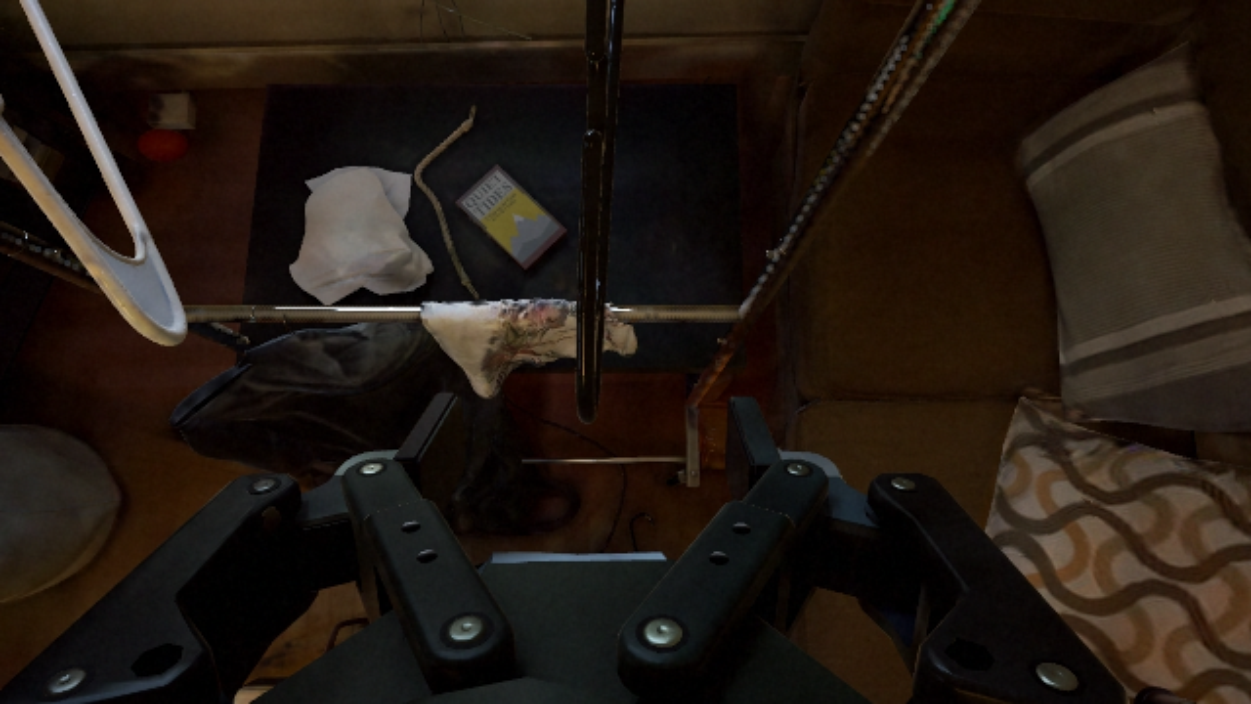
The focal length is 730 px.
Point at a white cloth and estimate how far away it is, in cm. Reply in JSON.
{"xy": [372, 249], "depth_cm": 128.5}
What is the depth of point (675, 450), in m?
1.70
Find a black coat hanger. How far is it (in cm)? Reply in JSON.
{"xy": [589, 352], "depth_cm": 25.5}
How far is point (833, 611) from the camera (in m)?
1.21
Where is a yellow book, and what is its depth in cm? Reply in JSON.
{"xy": [534, 239], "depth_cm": 130.9}
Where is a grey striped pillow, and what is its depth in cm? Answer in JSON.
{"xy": [1128, 212], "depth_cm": 117.0}
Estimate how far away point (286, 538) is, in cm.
13.3
